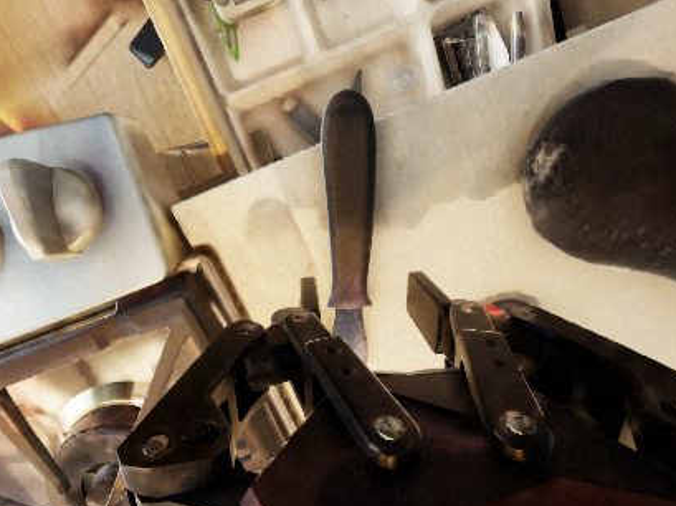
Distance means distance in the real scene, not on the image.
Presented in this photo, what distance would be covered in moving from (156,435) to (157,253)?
0.14 meters

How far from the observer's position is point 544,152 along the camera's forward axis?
0.20 meters

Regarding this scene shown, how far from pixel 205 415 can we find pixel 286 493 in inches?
1.03

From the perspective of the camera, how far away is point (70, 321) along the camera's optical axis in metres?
0.20

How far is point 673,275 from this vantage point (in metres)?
0.23

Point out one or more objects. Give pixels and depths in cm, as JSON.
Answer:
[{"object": "knife", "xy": [347, 156], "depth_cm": 19.7}]

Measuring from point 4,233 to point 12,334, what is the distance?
0.202ft

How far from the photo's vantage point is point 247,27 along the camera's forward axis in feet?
1.03

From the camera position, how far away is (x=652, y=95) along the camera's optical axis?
0.19 metres

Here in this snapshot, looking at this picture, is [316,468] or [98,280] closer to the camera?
[316,468]

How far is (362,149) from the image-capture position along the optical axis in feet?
0.65

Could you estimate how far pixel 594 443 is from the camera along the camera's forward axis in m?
0.08

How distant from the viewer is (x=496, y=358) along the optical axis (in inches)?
3.70

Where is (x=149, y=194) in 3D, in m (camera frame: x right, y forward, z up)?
(-0.118, 0.198, 0.036)

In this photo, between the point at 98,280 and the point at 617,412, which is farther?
the point at 98,280

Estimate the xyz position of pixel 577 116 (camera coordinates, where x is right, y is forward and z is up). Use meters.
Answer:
(0.120, 0.196, 0.071)
